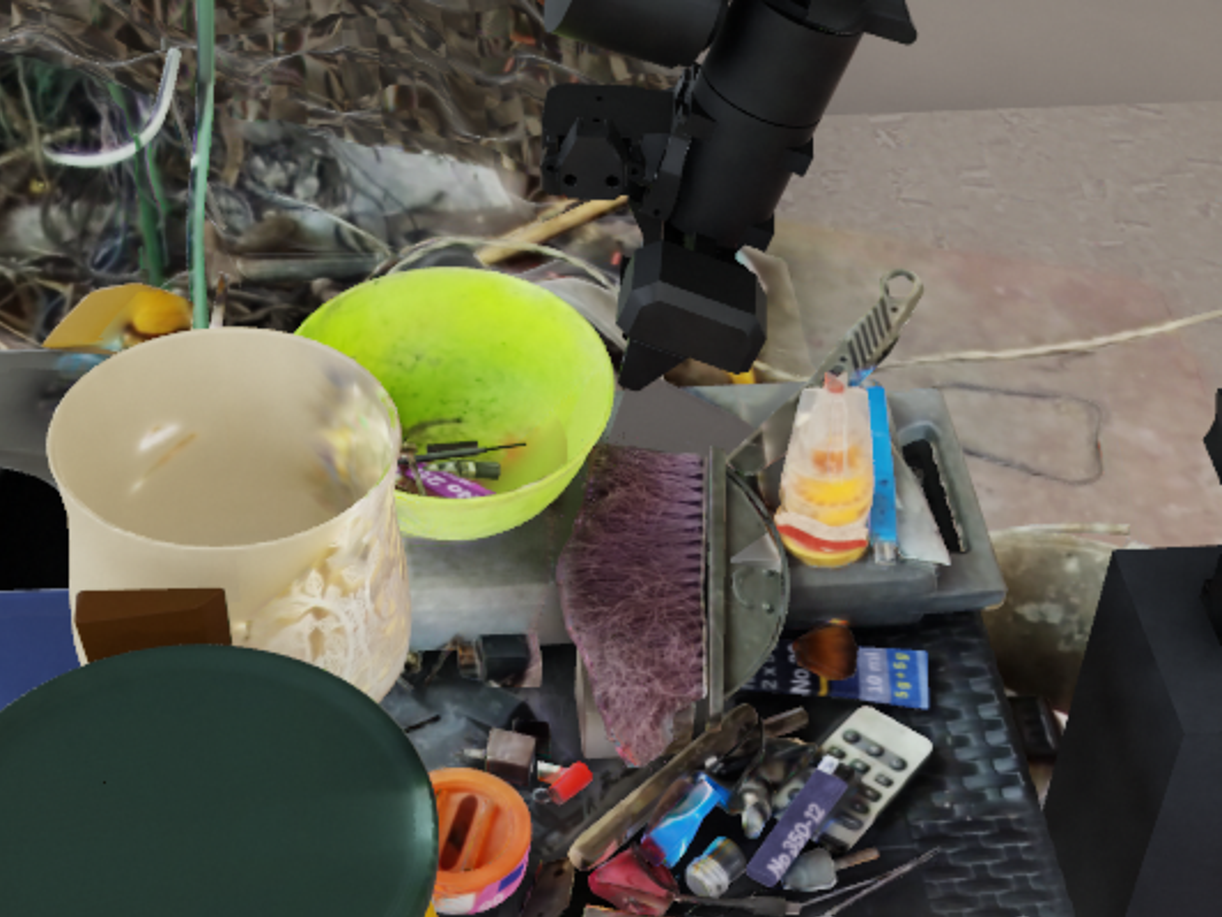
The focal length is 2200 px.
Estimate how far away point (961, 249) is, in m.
2.608
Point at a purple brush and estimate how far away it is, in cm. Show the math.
Location: (662, 633)
Edges: (560, 604), (705, 604)
Size in the image = 705 - 560 = 145 px
Actual size ≈ 7.4 cm
Depth = focal length · actual size / size in the image = 2200 · 7.4 / 145 = 112.3 cm
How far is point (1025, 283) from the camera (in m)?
2.560
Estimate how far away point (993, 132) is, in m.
2.785
